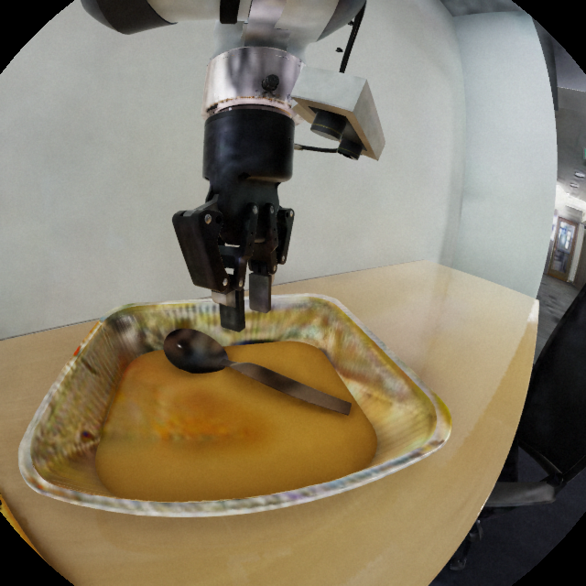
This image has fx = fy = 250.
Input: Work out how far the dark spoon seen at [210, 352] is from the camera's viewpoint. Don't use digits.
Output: thirty centimetres
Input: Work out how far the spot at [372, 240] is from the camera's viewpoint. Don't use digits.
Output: seventy-eight centimetres
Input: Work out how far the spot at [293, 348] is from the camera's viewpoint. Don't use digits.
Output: thirty-three centimetres
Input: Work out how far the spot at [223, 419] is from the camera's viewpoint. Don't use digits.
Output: twenty-one centimetres
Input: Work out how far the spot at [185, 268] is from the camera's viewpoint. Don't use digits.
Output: forty-seven centimetres
